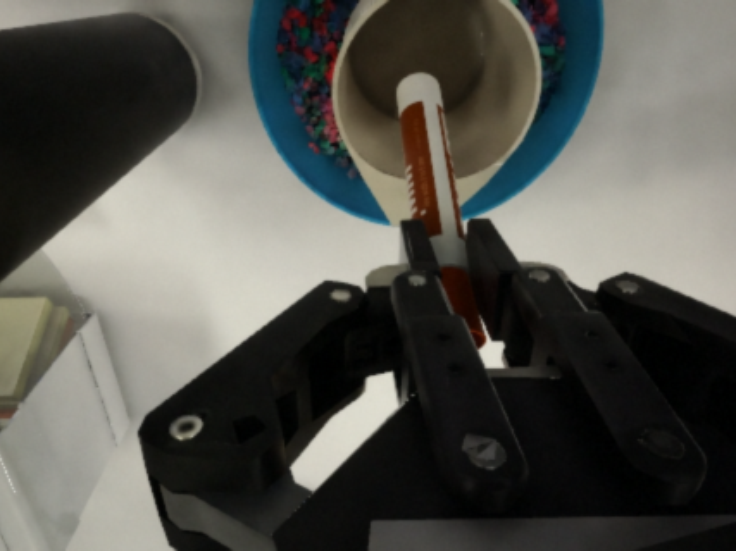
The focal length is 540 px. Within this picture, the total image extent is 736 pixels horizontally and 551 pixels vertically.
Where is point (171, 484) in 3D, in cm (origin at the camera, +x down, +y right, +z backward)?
(3.3, -3.1, -8.5)

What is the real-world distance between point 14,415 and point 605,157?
402 mm

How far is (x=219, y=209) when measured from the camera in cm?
37.7

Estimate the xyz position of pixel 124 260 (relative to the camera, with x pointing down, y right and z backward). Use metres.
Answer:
(-0.011, -0.179, -0.394)

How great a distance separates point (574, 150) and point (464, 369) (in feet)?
1.03

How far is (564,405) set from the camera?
0.10 meters

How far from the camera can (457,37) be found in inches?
11.32

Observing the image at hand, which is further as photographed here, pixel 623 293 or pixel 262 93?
pixel 262 93

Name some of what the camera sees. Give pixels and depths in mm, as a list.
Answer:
- marker [449,248]: 169 mm

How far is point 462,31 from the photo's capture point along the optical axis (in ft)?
0.94

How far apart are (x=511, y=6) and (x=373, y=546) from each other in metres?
0.18

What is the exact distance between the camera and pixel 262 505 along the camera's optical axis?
0.275 feet

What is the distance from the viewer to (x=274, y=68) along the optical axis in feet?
0.95

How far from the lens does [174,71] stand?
28.6 centimetres

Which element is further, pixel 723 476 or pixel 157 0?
pixel 157 0

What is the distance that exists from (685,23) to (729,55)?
3.7 cm

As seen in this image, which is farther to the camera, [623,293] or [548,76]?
[548,76]

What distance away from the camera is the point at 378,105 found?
30.6cm
